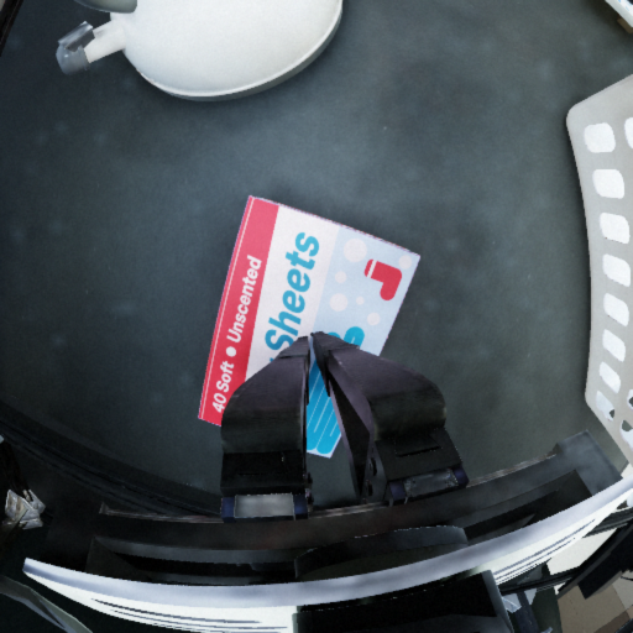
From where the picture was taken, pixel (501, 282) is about 17 cm away.
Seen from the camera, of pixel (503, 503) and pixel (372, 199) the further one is pixel (372, 199).
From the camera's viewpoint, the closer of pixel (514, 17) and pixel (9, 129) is pixel (514, 17).
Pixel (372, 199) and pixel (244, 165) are 7 cm apart.
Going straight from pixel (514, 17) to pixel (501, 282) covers 18 cm.
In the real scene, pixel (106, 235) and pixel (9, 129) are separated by 15 cm, point to point.
